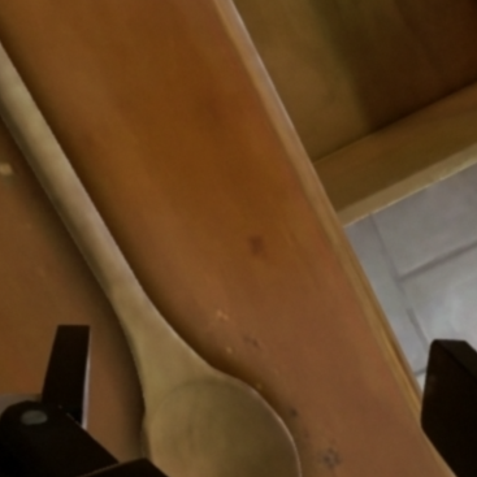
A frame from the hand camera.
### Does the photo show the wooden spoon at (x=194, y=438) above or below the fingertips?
below

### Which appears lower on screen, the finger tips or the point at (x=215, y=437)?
the point at (x=215, y=437)

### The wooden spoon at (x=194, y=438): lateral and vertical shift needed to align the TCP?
0.3 cm left and 8.7 cm down

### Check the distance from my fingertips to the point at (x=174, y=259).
12.1 cm

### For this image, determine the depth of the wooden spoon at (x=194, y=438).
29.4 cm

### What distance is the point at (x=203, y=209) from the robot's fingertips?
12.0 cm

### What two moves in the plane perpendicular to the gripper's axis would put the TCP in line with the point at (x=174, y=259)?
1.1 cm left and 1.7 cm down

